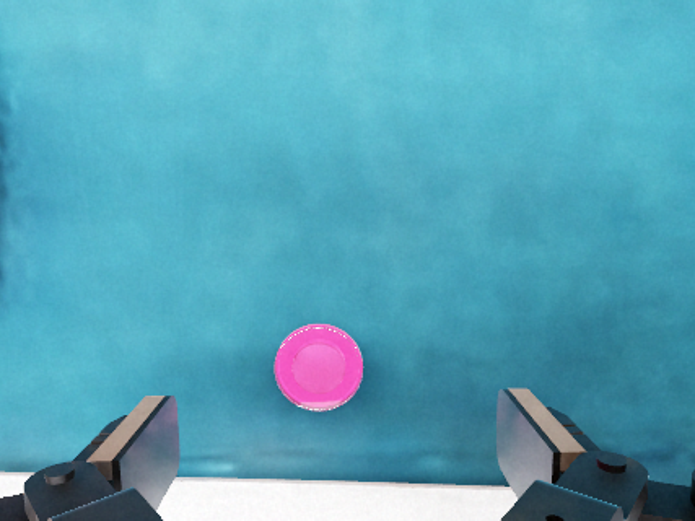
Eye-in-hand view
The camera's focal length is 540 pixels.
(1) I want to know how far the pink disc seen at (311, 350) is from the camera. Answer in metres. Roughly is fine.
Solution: Maybe 0.18 metres.
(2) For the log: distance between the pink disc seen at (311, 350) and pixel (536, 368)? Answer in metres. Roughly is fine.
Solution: Around 0.08 metres, point to point.
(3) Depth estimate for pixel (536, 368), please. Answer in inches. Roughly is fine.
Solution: It's 7 inches away.
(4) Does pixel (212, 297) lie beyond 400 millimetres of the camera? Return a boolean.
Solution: False
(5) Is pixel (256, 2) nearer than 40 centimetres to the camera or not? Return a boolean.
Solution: True
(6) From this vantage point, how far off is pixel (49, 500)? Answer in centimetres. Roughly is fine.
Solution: That's 9 centimetres.
